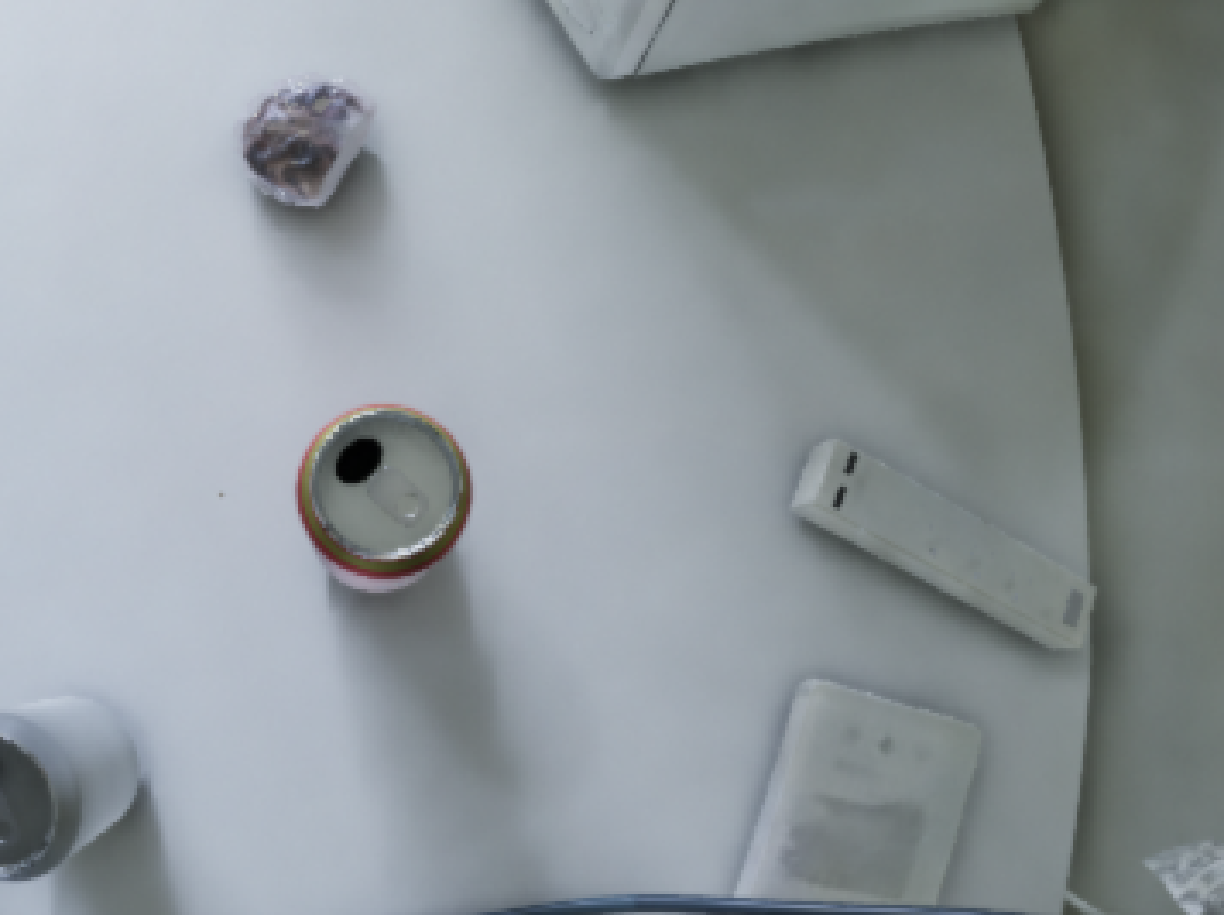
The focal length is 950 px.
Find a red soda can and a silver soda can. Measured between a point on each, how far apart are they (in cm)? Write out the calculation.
Red soda can: pixel (378, 491), depth ≈ 33.5 cm
Silver soda can: pixel (80, 755), depth ≈ 32.4 cm
Gap in the image plane ≈ 15.5 cm
Depth gap = 33.5 - 32.4 = 1.1 cm
Distance = sqrt(gap in the image plane^2 + depth gap^2) = sqrt(15.5^2 + 1.1^2) = 15.5 cm
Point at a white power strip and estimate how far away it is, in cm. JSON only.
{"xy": [900, 515], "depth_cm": 47.2}
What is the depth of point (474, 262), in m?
0.48
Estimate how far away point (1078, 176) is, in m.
0.56
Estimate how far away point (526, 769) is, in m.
0.44
